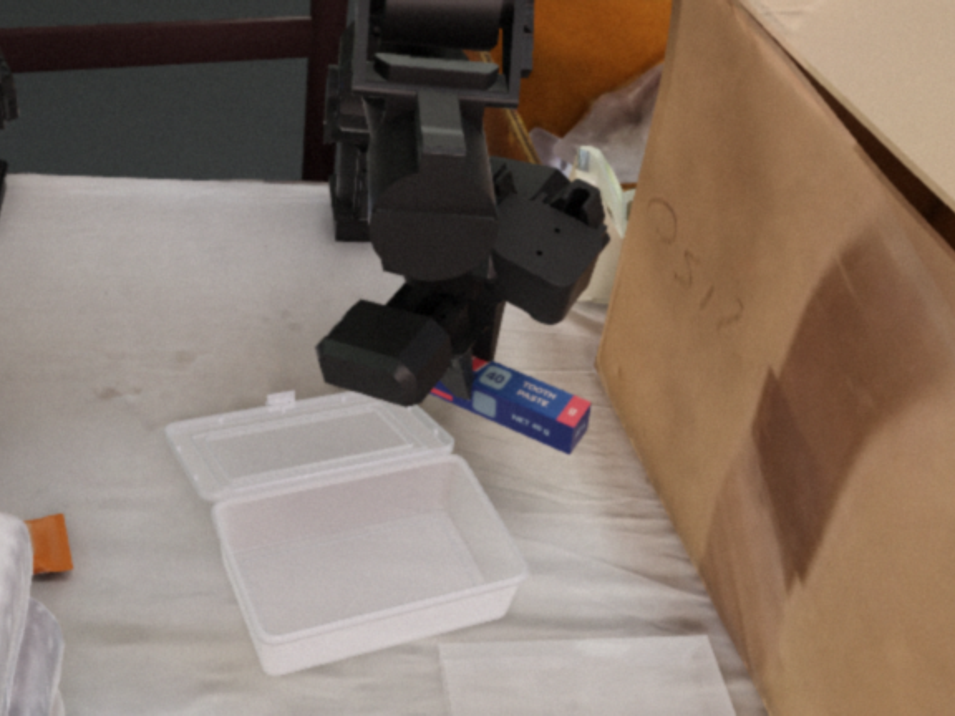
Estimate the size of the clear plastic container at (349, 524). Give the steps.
Real size ≈ 15.7 cm
Edge pixels: (222, 553), (477, 479)
Size in pixels = sqrt((477 - 222)^2 + (553 - 479)^2) = 266 px
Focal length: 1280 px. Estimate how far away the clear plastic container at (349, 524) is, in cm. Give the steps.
Distance from the camera = focal length * real size / size in pixels = 1280 * 15.7 / 266 = 75.5 cm
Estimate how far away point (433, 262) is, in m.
0.57
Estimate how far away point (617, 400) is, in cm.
87.3
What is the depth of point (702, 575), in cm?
76.1
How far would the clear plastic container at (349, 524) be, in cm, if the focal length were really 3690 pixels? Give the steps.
Distance from the camera = focal length * real size / size in pixels = 3690 * 15.7 / 266 = 217.8 cm
